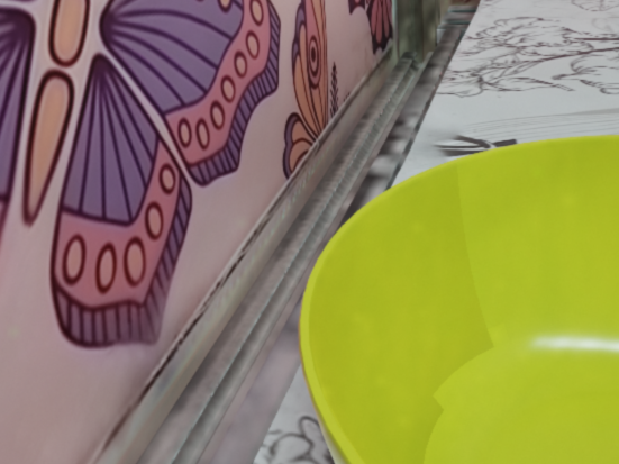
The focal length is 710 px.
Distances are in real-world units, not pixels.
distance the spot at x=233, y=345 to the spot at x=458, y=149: 11 cm
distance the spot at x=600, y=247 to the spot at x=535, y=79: 19 cm
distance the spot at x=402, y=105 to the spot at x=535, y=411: 34 cm
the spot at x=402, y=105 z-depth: 46 cm
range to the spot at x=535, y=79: 32 cm
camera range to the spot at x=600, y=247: 15 cm
